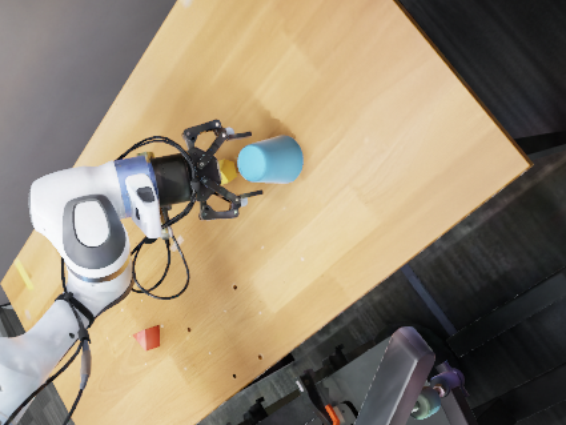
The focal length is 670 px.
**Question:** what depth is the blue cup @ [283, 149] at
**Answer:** About 1048mm.

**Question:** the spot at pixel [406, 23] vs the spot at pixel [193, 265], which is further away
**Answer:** The spot at pixel [193, 265].

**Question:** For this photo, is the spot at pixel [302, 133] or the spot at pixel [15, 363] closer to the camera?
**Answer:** The spot at pixel [15, 363].

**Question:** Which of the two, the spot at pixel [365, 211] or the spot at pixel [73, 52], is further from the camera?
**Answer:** The spot at pixel [73, 52].

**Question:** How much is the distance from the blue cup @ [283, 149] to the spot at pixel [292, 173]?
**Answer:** About 44mm.

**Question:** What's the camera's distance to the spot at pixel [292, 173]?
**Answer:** About 1070mm.

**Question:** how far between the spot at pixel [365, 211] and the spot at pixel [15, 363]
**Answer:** About 544mm.

